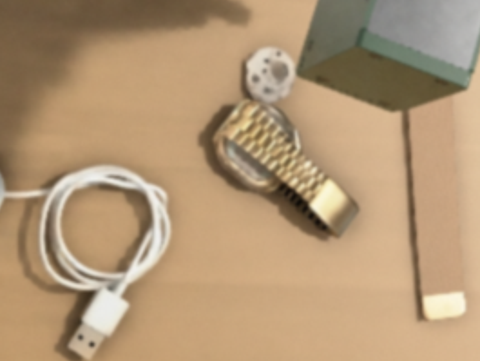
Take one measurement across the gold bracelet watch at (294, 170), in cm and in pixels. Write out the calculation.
True size ≈ 7.6 cm
Opposite edges: (226, 119), (354, 216)
Size in pixels = √((354 − 226)² + (216 − 119)²) = 161 px
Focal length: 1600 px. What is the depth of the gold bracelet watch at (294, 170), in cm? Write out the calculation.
Depth = focal length × true size ÷ size in pixels = 1600 × 7.6 ÷ 161 = 75.5 cm
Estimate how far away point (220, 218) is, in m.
0.734
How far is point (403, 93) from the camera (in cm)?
57.5
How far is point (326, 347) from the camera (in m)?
0.740
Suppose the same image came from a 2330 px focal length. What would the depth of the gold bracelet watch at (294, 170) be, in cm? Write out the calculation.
Depth = focal length × true size ÷ size in pixels = 2330 × 7.6 ÷ 161 = 110.0 cm
